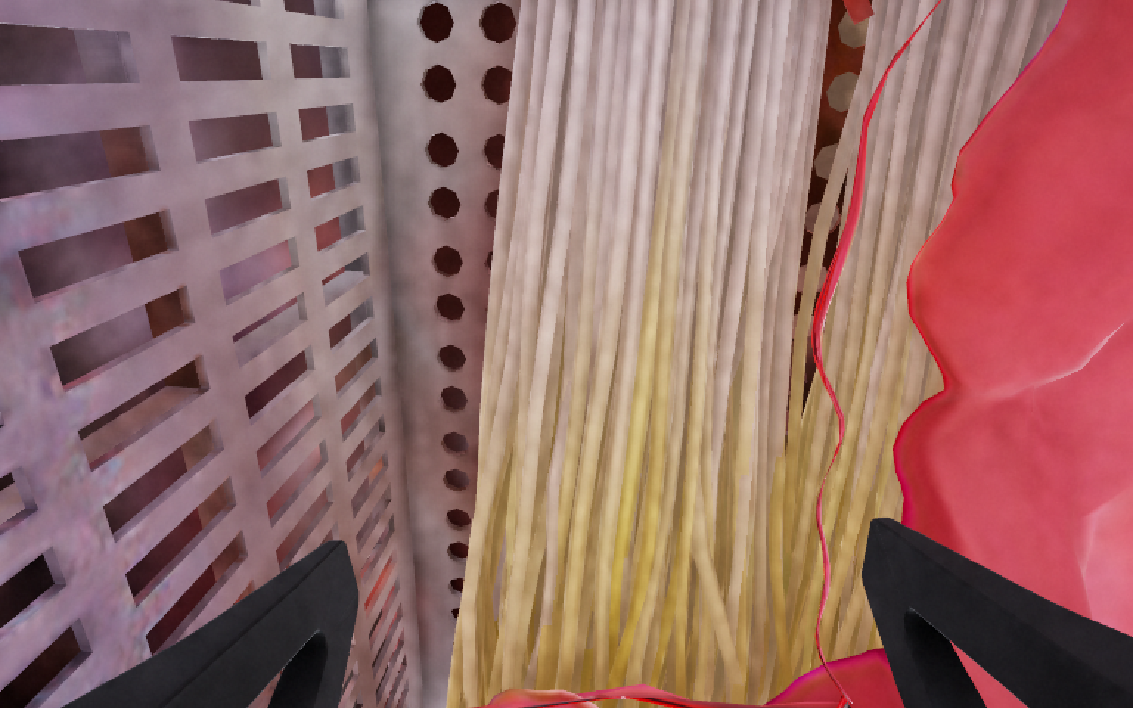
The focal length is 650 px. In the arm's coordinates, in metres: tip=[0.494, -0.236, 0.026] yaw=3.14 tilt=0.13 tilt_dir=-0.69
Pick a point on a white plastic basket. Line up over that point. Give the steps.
White plastic basket: at (416, 488)
Where the gripper would land: (620, 373)
Gap right in the image ≈ -0.097 m
Gap up in the image ≈ -0.086 m
Image right, in the arm's axes = (cos(yaw), sin(yaw)) = (cos(3.14), sin(3.14)) = (-1.000, 0.002)
Image up, in the arm's axes = (-sin(yaw), cos(yaw)) = (-0.002, -1.000)
Move = gap right × image right + gap up × image up = -0.097 × (-1.000, 0.002) + (-0.086) × (-0.002, -1.000) = (0.097, 0.086) m
Target = tip + move = (0.494, -0.236) + (0.097, 0.086) = (0.591, -0.150) m
Distance to move = √(0.097² + 0.086²) = 0.130 m
Lined up already (within 0.02 m)? 0.130 ≥ 0.02, so no
